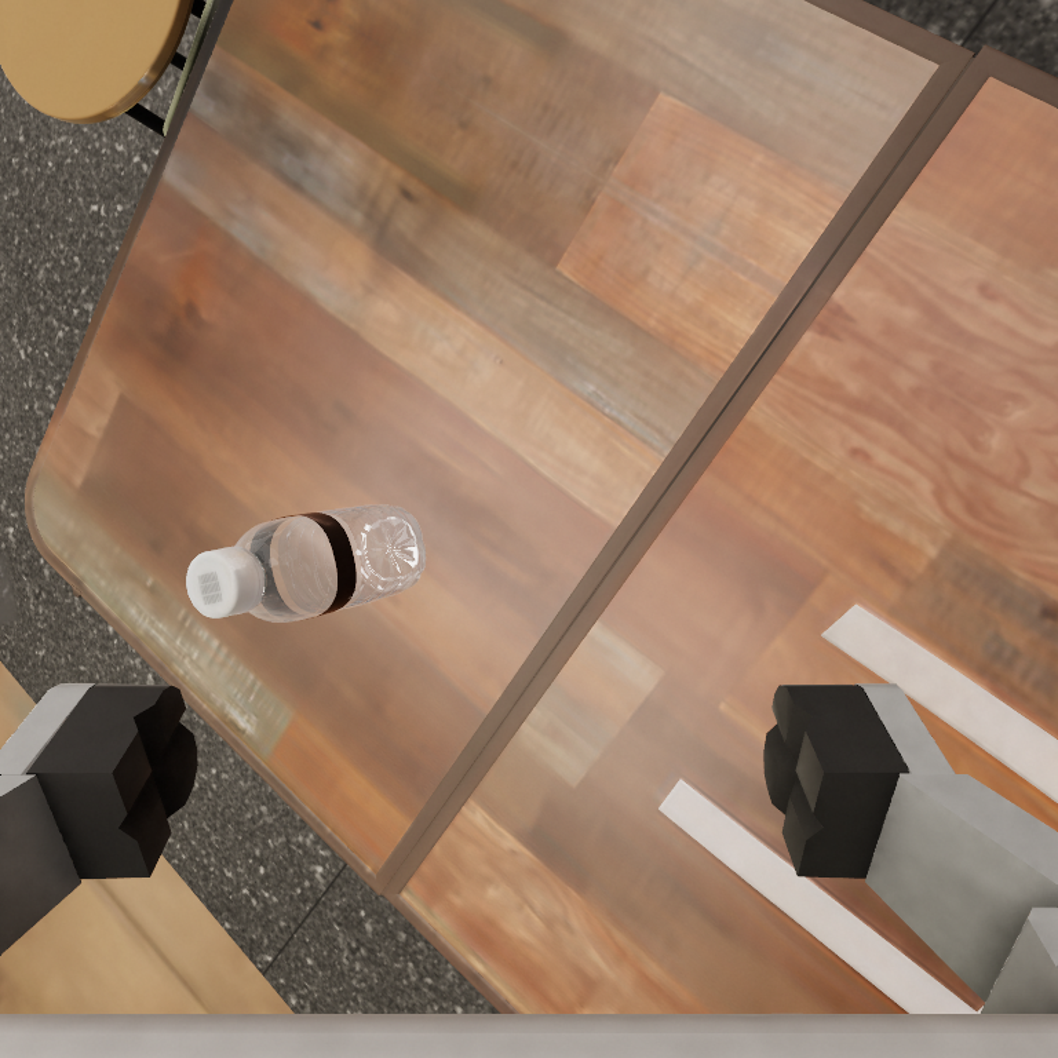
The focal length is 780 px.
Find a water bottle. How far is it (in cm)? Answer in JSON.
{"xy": [325, 543], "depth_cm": 41.2}
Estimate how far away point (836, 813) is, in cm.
8.9
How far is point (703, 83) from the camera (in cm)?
41.4
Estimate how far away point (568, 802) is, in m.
0.482
